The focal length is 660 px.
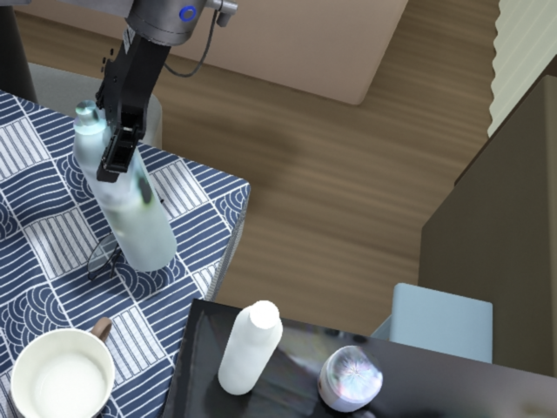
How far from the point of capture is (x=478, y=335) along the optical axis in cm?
118.2

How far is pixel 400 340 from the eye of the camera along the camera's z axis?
1154 millimetres

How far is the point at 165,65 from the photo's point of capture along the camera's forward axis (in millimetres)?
591

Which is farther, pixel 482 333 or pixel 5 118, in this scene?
pixel 482 333

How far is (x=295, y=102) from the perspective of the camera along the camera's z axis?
192.5 cm

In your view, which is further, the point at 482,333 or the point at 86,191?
the point at 482,333

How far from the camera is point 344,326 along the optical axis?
1.628m

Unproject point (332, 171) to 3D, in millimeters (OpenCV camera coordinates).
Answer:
(152, -103, 1833)

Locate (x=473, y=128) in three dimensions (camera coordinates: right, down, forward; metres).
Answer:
(0.589, -0.244, 1.988)

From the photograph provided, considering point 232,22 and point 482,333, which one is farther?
point 232,22

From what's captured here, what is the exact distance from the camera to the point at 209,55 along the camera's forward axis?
1875 millimetres

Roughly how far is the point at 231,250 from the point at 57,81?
80.2 cm

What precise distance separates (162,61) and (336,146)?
1.373 metres

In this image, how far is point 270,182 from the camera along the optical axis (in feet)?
5.856

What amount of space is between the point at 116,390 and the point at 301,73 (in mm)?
1282

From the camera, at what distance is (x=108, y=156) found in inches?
22.25

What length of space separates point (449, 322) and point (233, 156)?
2.731 ft

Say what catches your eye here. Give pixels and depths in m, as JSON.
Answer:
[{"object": "black thin rimmed eyeglasses", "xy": [102, 257], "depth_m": 0.787}, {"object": "white bottle", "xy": [249, 355], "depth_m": 0.565}, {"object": "jar", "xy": [358, 377], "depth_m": 0.678}, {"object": "beige mug", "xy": [64, 373], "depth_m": 0.745}]
